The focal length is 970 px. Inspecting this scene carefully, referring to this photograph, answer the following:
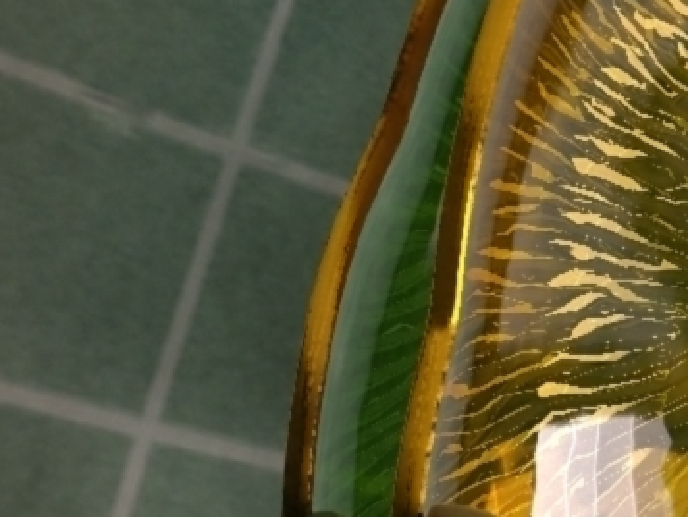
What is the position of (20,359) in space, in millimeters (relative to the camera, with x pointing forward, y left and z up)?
(122, 40, -12)

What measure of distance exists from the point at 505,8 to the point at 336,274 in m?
0.031

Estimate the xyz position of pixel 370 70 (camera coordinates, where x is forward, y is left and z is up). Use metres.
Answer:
(0.141, -0.004, 0.027)

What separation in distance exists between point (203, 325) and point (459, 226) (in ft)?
0.168

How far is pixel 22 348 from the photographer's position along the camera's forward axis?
122 mm

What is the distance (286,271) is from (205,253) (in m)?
0.012

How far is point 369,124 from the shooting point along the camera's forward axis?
14.0 centimetres

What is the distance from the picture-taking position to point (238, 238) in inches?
5.24

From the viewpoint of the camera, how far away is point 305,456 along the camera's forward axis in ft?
0.305

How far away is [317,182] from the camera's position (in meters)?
0.137

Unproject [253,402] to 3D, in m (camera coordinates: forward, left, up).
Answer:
(0.133, 0.012, -0.019)

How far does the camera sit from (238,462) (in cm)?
13.1

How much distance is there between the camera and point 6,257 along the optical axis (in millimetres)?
123

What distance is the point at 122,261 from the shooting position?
0.128 m

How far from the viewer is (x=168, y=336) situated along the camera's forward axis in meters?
0.129

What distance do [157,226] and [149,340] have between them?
0.015 m

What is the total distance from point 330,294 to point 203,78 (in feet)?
0.164
